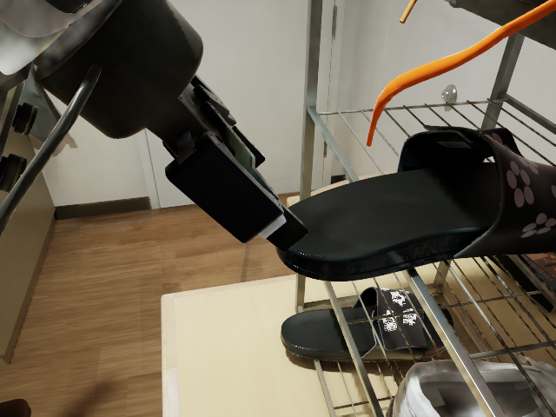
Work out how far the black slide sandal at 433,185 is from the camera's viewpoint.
roughly 39.1 cm
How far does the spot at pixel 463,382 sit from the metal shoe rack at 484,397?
roughly 20.8 cm
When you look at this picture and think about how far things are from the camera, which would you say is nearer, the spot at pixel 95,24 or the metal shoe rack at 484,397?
the spot at pixel 95,24
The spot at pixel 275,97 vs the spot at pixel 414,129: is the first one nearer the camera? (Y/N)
N
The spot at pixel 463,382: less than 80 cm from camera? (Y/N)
Y
